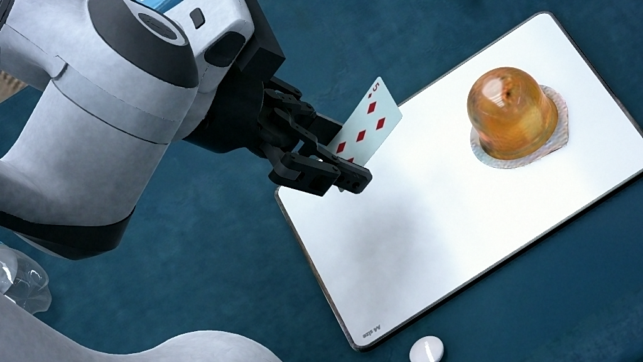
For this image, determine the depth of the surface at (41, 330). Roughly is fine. 107 centimeters.
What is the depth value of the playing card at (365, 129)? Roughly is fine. 163 centimeters.
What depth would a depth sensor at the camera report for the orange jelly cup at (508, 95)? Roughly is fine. 165 centimeters.
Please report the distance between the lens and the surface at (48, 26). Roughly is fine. 141 centimeters.
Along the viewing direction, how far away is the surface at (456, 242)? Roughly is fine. 165 centimeters.
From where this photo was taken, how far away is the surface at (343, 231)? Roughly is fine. 172 centimeters.
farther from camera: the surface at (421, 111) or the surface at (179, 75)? The surface at (421, 111).
